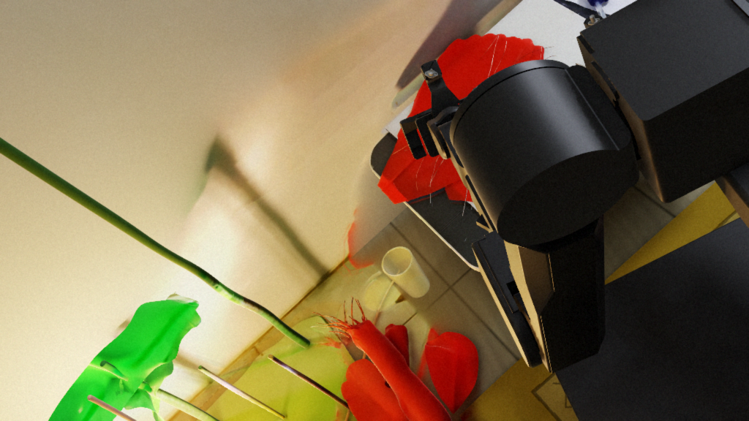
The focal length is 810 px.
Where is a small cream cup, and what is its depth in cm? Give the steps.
Pixel: (405, 275)
Edges: (396, 283), (417, 262)
Span in the image = √((417 − 396)² + (283 − 262)²) = 30 px
Actual span ≈ 6.0 cm
Distance = focal length × actual span / span in the image = 810 × 6.0 / 30 = 162.0 cm
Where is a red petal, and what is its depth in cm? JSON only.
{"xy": [450, 355], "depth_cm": 147.7}
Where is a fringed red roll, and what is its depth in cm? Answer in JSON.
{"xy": [412, 406], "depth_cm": 145.5}
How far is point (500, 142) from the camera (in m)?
0.630
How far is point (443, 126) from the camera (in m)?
1.151
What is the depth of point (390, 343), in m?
1.569
